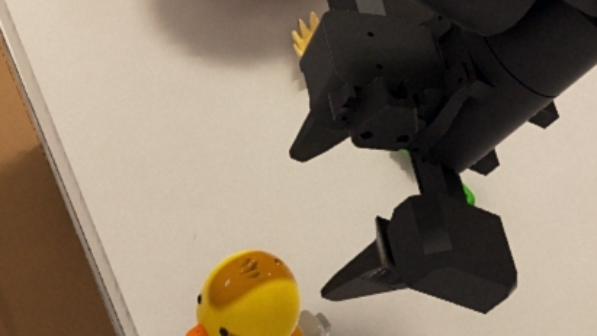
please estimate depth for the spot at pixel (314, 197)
1079 mm

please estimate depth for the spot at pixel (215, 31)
1167 mm

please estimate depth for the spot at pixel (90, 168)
1113 mm

